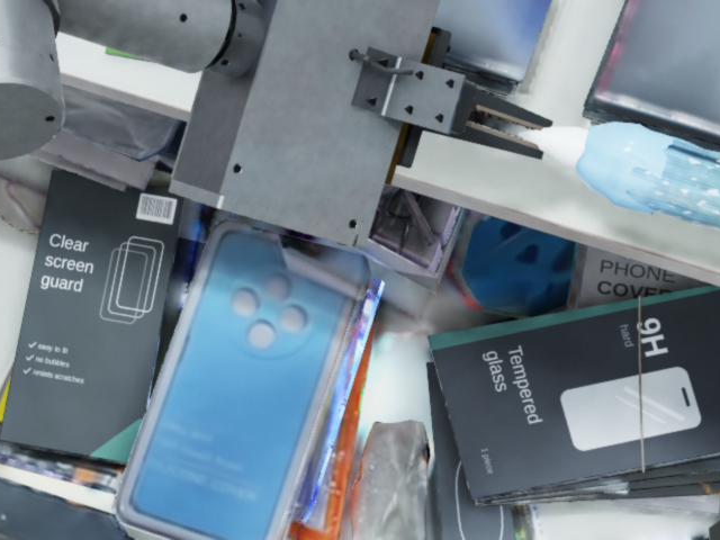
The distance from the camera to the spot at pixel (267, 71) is 1.12m.
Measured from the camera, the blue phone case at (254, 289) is 1.56m away.
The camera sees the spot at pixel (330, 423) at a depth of 1.55m.
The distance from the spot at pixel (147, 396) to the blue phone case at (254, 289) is 0.09m.
